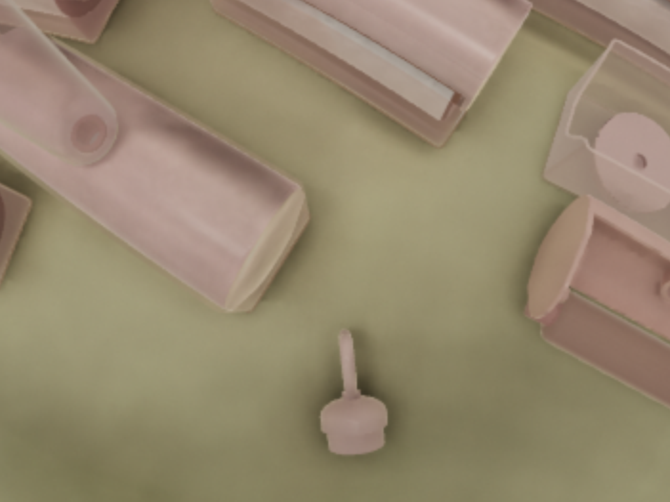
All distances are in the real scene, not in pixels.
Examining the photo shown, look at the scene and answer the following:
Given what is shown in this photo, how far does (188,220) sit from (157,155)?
0.020 m

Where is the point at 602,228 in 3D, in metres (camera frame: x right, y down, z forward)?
(0.095, -0.007, 0.173)

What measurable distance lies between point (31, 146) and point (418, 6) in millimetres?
118

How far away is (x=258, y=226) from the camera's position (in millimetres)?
129

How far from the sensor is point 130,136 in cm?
13.2

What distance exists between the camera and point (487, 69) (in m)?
0.137

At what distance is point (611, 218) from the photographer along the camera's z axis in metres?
0.152

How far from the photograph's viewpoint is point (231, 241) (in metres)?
0.128

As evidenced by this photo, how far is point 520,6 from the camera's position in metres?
0.137

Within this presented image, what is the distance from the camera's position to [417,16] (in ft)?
0.453

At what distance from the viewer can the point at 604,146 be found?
181 millimetres

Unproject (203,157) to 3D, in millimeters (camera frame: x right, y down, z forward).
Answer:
(-34, -24, 133)

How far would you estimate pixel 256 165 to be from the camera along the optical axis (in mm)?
138

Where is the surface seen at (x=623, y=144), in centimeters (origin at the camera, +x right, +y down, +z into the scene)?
(11.1, -4.0, 18.1)
